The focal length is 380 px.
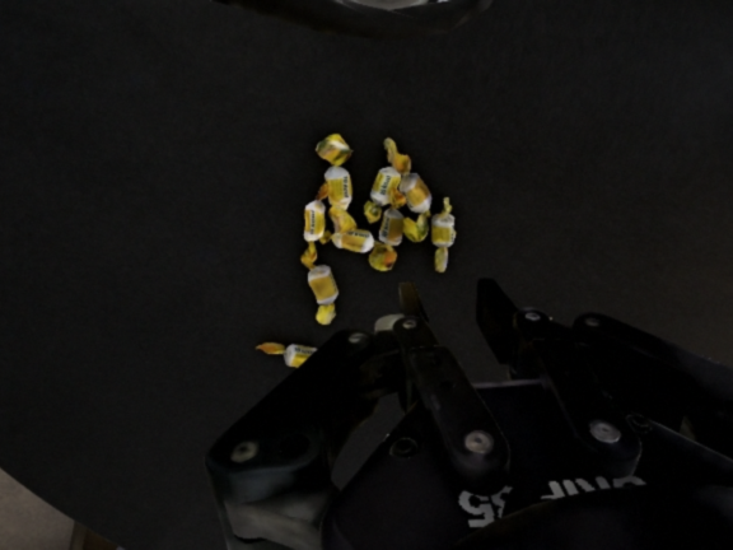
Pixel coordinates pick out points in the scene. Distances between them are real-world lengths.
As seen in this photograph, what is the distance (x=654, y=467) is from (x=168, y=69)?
0.274 meters

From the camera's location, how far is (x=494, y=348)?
0.144 meters

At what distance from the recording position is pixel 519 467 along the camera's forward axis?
71 millimetres

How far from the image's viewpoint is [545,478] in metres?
0.068

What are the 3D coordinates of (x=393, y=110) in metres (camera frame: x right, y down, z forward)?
(0.018, -0.100, 0.228)

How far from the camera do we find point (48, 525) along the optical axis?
1418mm

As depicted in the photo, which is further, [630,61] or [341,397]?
[630,61]

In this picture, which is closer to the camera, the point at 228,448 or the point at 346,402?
the point at 228,448

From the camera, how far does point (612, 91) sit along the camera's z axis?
0.220m

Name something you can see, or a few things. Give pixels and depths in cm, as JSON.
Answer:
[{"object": "wrapped candy", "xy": [393, 233], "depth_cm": 24.0}]

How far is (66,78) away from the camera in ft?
0.747

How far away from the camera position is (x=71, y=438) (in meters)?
0.319

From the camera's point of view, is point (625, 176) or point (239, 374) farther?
point (239, 374)

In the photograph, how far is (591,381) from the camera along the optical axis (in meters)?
0.084

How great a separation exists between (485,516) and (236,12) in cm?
25.4

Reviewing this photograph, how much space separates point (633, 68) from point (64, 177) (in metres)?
0.353

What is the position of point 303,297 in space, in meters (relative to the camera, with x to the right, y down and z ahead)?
(-0.043, 0.016, 0.274)

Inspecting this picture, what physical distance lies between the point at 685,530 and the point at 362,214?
231 millimetres
